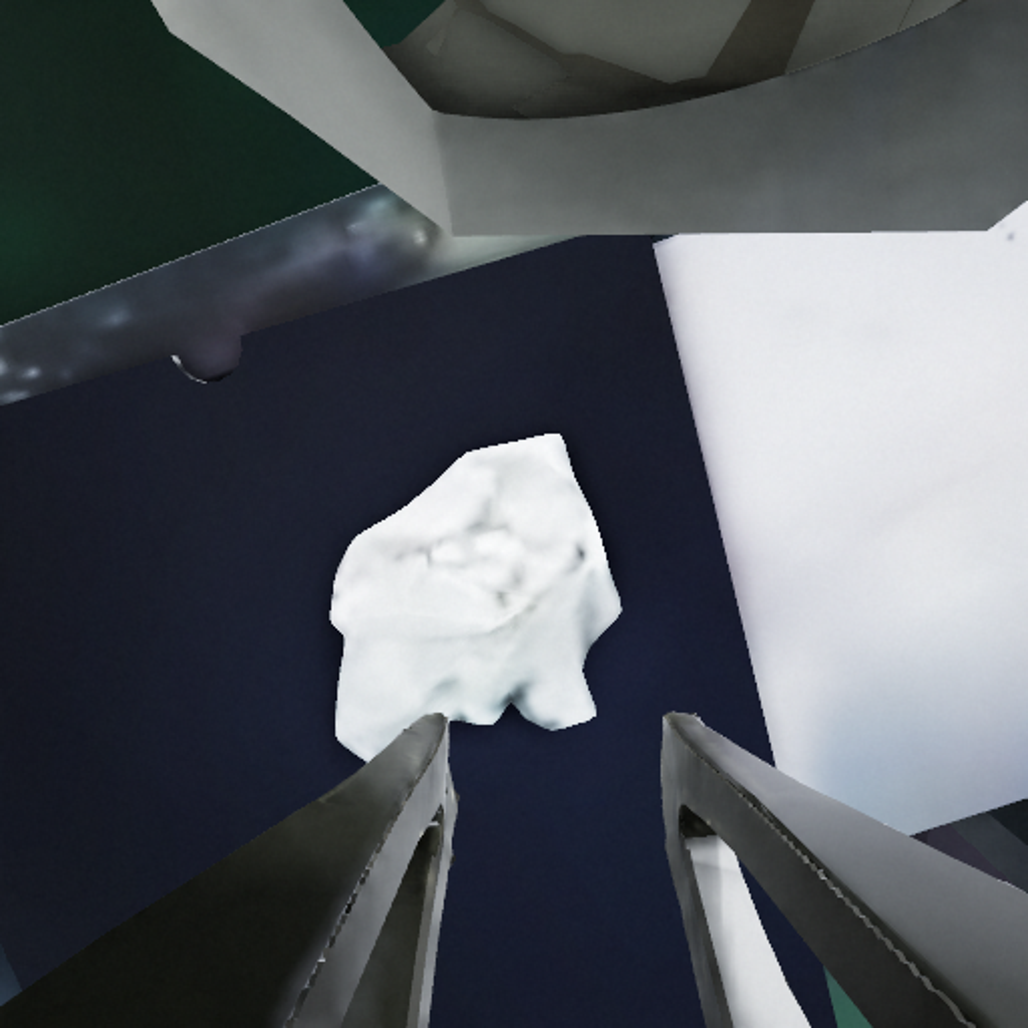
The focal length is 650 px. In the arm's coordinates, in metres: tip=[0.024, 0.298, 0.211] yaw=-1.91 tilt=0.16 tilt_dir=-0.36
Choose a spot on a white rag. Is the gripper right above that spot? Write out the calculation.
White rag: pixel (484, 577)
Where the gripper would land: (528, 540)
Gap right in the picture ≈ -0.019 m
Gap up in the picture ≈ -0.016 m
Picture right, in the arm's axes = (cos(yaw), sin(yaw)) = (cos(-1.91), sin(-1.91)) = (-0.333, -0.943)
Picture up, in the arm's axes = (-sin(yaw), cos(yaw)) = (0.943, -0.333)
Move = gap right · picture right + gap up · picture up = -0.019 · (-0.333, -0.943) + (-0.016) · (0.943, -0.333) = (-0.009, 0.023) m
Goal = tip + move = (0.024, 0.298) + (-0.009, 0.023) = (0.015, 0.321) m
Distance to move = √((-0.009)² + 0.023²) = 0.025 m
Lined up (within 0.02 m)? 0.025 ≥ 0.02, so no
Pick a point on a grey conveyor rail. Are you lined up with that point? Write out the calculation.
Grey conveyor rail: pixel (217, 278)
Where the gripper would land: (528, 540)
Gap right in the picture ≈ -0.130 m
Gap up in the picture ≈ 0.109 m
Picture right, in the arm's axes = (cos(yaw), sin(yaw)) = (cos(-1.91), sin(-1.91)) = (-0.333, -0.943)
Picture up, in the arm's axes = (-sin(yaw), cos(yaw)) = (0.943, -0.333)
Move = gap right · picture right + gap up · picture up = -0.130 · (-0.333, -0.943) + 0.109 · (0.943, -0.333) = (0.146, 0.086) m
Goal = tip + move = (0.024, 0.298) + (0.146, 0.086) = (0.170, 0.384) m
Distance to move = √(0.146² + 0.086²) = 0.169 m
Lined up (within 0.02 m)? 0.169 ≥ 0.02, so no
